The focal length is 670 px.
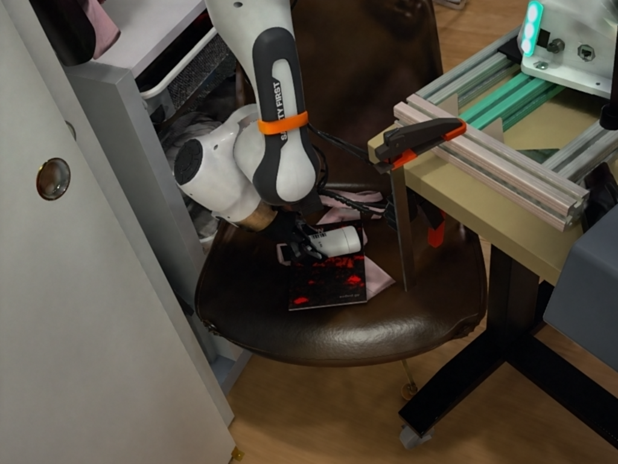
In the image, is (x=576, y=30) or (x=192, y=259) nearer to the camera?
(x=576, y=30)

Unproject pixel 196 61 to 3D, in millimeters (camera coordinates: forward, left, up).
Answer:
(1250, 208, 315)

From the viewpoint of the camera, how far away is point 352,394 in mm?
1606

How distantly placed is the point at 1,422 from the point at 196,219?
680 mm

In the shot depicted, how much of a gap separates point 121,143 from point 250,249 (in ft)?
1.052

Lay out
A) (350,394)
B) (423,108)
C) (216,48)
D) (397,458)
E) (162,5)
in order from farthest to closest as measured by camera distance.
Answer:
(350,394)
(397,458)
(216,48)
(162,5)
(423,108)

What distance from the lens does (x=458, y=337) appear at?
3.734 feet

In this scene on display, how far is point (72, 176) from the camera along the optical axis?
87.4 cm

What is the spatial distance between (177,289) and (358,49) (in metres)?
0.647

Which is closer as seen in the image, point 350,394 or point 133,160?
point 133,160

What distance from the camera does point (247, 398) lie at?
164.0 cm

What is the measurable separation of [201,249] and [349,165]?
0.355 m

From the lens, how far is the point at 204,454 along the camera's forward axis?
4.629ft

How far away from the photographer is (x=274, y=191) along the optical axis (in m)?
0.935

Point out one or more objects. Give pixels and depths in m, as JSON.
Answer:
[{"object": "basket drawer", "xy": [159, 92], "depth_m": 1.129}, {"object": "white cylindrical container", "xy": [346, 238], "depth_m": 1.226}, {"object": "pink fabric strip", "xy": [372, 272], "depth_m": 1.234}]

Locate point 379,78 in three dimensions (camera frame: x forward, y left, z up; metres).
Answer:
(1.290, -0.136, 0.294)

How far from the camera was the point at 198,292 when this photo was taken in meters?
1.251

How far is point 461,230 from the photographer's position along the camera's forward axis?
4.139 ft
